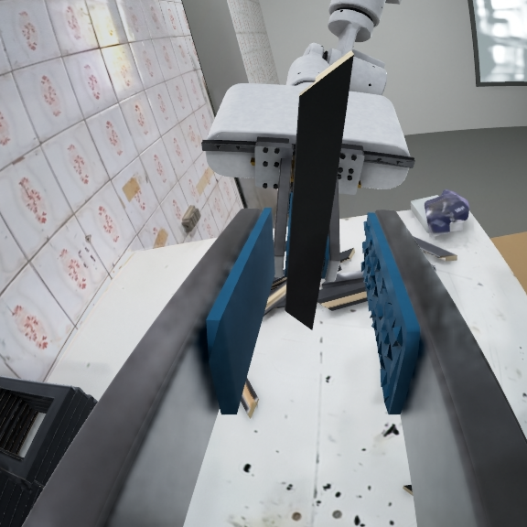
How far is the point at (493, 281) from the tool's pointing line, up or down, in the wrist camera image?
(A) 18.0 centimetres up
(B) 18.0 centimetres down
(B) 18.0 centimetres down
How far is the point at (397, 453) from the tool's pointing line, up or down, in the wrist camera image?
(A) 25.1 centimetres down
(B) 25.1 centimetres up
(A) 25.1 centimetres down
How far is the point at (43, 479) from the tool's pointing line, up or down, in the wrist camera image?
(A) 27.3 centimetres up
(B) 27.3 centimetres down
(B) 27.3 centimetres down
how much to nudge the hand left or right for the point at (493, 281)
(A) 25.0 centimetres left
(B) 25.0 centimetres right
(B) 25.0 centimetres right
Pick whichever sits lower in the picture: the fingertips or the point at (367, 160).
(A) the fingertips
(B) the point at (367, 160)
(A) the fingertips
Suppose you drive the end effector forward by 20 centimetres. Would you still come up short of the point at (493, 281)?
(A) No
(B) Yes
(B) Yes
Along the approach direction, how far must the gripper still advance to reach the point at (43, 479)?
1.5 centimetres
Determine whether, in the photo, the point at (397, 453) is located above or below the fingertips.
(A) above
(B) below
(B) below
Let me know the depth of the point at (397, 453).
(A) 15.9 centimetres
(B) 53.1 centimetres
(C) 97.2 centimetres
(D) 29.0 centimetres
(D) 29.0 centimetres
